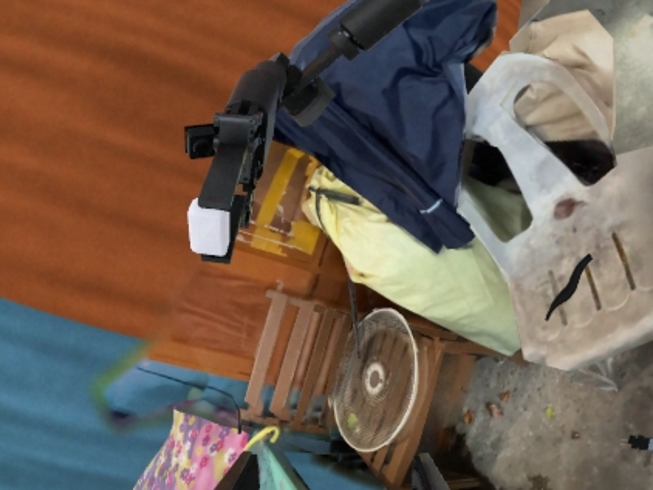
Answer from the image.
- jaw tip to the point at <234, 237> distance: 177mm.
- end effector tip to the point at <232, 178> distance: 186mm.
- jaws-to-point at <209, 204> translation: Left: 81mm; up: 139mm; forward: 51mm.
